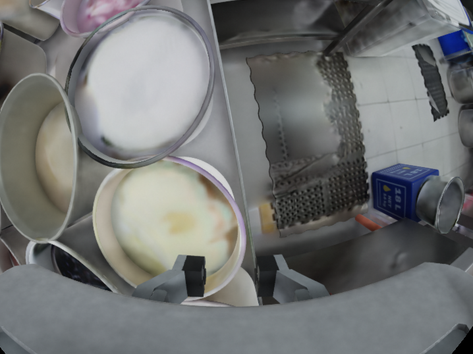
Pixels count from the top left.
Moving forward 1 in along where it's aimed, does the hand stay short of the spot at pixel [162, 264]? Yes.
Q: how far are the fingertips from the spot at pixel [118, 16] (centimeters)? Close to 19.2 cm.
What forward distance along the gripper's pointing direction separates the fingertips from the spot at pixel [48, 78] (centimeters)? Looks like 1.9 cm.
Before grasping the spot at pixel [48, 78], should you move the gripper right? No.
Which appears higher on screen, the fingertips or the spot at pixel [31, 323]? In the picture, the fingertips appear higher than the spot at pixel [31, 323].
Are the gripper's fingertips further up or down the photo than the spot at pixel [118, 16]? The gripper's fingertips are further down in the photo.
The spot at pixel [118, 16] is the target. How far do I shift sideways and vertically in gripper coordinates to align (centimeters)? The alignment correction needed for the spot at pixel [118, 16] in the tool frame is 8.7 cm to the left and 17.0 cm up.
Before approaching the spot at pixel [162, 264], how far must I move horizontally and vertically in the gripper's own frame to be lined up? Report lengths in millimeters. It's 61 mm to the left and 40 mm down in the gripper's frame.
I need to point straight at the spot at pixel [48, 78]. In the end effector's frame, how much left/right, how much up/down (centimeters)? To line the gripper up with the spot at pixel [48, 78] in its own frame, it should move 15.0 cm to the left and 12.6 cm up.
